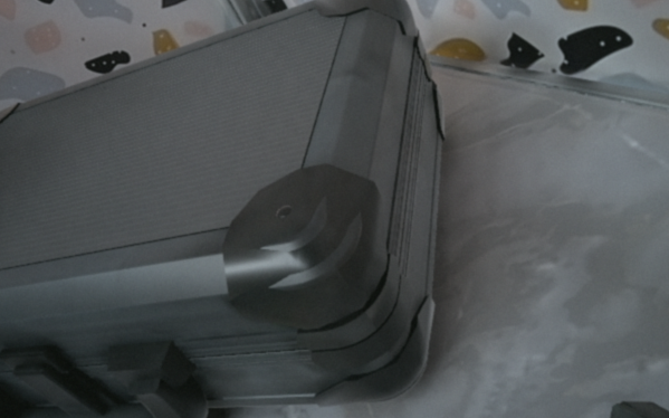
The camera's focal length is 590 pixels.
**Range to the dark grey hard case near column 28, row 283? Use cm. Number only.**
24.7

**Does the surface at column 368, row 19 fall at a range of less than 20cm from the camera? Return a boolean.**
false

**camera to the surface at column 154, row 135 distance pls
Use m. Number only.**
0.298

